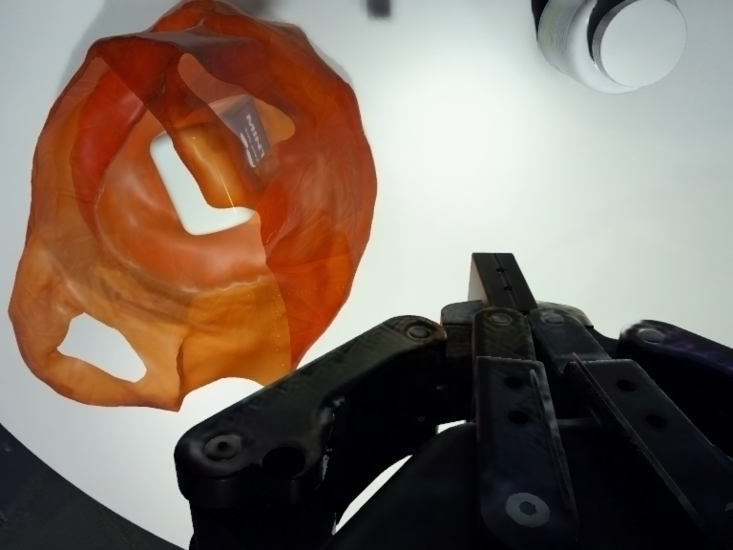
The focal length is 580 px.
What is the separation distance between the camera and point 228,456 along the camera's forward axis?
0.279 ft

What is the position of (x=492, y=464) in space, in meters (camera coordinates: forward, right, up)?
(0.079, 0.017, -0.026)

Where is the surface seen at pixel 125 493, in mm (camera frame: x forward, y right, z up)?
(559, -232, -210)

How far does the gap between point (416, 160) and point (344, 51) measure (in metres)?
0.085

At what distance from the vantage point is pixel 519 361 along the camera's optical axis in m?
0.102

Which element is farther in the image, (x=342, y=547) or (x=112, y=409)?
(x=112, y=409)

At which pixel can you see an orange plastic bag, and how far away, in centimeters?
[110, 208], 41.1 centimeters

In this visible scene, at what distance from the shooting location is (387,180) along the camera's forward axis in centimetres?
40.5

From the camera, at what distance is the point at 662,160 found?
1.282 feet

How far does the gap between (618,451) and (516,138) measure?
32.9cm

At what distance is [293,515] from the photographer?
92 mm

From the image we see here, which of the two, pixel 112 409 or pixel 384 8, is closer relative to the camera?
pixel 384 8

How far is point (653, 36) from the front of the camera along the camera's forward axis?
0.268 metres

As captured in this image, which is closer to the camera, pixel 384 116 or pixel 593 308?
pixel 384 116

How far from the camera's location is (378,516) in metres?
0.079

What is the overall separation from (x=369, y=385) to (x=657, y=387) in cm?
4.8

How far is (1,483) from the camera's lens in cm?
163.9

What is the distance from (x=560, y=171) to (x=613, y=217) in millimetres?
53
